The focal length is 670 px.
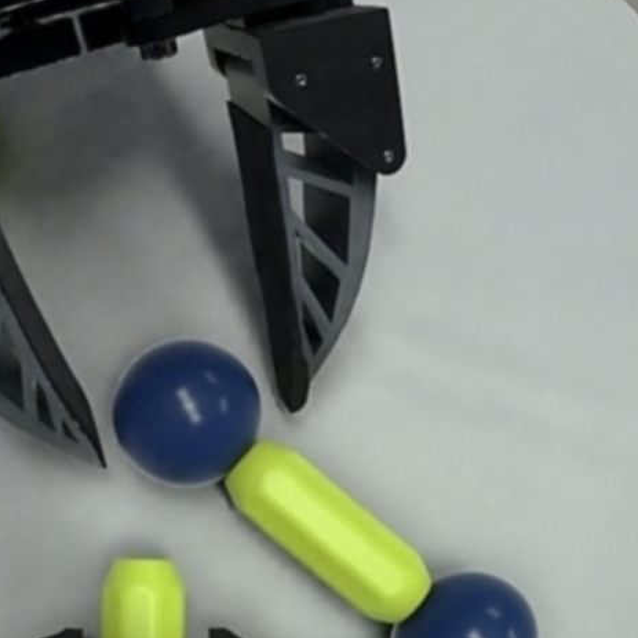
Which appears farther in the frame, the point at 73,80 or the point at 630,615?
the point at 73,80

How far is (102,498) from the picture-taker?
0.521ft

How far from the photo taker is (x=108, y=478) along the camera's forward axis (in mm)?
161

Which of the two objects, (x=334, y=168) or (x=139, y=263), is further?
(x=139, y=263)

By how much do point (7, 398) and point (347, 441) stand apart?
8.8 cm

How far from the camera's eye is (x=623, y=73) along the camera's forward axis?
0.241 m

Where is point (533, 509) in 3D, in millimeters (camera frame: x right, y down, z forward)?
(60, 52, 175)

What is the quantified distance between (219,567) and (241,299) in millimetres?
72

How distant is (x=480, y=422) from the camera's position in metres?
0.181

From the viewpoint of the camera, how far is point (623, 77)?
0.787 ft

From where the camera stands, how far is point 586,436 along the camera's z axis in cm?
18.5

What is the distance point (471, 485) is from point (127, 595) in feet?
0.307

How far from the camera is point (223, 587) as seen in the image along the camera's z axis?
156mm

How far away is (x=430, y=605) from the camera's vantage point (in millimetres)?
138

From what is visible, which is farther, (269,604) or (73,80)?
(73,80)

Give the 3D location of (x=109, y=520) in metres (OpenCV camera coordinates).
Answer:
(-0.051, 0.051, 0.157)

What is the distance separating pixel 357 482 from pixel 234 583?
0.132 feet
